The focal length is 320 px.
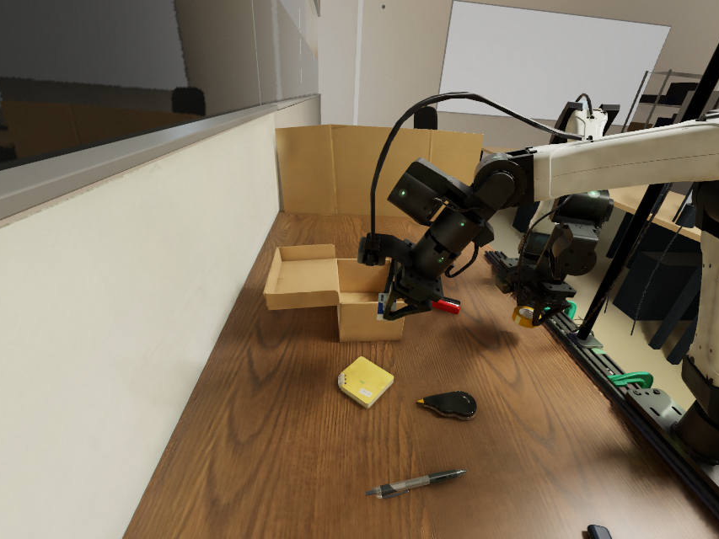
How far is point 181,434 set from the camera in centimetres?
48.6

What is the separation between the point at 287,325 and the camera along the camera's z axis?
0.717 metres

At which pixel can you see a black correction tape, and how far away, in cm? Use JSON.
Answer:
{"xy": [456, 399], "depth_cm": 54.1}

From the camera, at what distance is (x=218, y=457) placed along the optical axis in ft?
1.506

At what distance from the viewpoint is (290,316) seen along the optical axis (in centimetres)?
74.6

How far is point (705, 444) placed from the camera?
1.399 ft

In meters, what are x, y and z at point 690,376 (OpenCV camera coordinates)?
(0.460, 0.149, 0.427)

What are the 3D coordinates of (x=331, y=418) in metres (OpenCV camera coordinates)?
(-0.042, 0.240, 0.518)

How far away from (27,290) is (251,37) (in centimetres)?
106.2

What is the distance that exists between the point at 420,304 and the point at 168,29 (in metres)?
0.582

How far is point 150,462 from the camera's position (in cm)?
43.3

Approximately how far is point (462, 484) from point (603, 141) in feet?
1.509

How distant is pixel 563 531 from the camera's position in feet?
1.284

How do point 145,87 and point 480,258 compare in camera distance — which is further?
point 480,258

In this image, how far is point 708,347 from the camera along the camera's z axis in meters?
0.385

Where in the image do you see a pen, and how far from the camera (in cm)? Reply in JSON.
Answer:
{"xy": [384, 490], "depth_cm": 41.8}

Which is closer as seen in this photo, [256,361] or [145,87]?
[145,87]

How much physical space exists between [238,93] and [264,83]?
1.237ft

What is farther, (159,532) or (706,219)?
(159,532)
